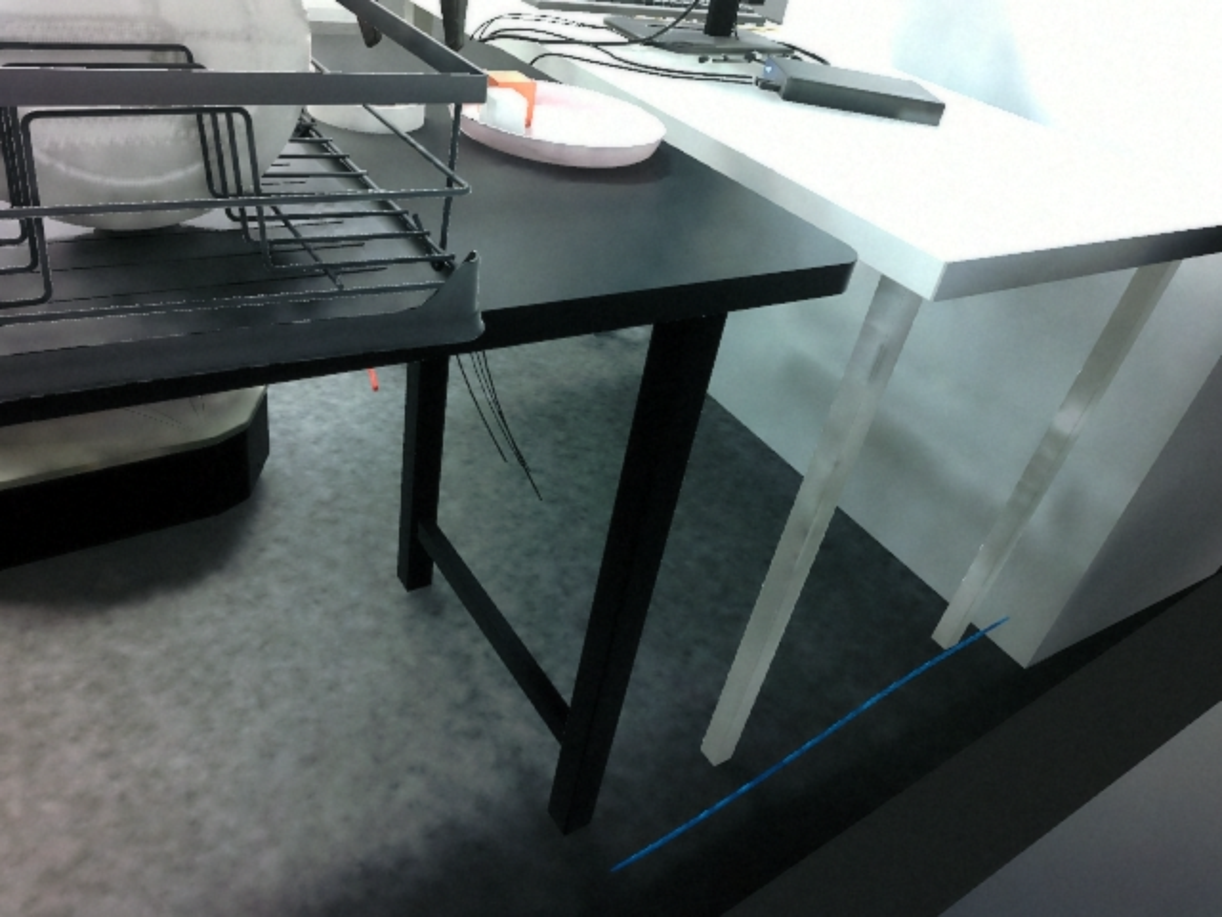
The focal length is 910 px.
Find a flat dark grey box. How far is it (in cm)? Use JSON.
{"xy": [848, 94], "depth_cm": 104.4}
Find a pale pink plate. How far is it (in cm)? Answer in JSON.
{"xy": [562, 117], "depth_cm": 81.4}
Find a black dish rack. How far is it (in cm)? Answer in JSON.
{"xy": [128, 77], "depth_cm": 31.8}
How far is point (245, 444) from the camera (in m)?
1.317
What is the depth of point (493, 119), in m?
0.706
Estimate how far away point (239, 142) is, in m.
0.455
